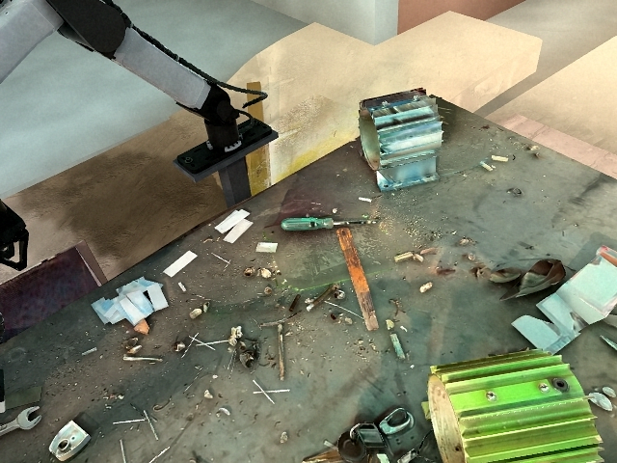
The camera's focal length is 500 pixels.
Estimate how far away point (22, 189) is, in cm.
239.6
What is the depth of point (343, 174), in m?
0.937
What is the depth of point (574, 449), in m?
0.452
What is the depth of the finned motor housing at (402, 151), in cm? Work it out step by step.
True size ≈ 16.4 cm
Endpoints: (390, 93), (410, 185)
Size in pixels = √((410 − 390)² + (185 − 93)²) = 94 px
Depth = focal length × true size ÷ size in pixels = 500 × 16.4 ÷ 94 = 87.2 cm
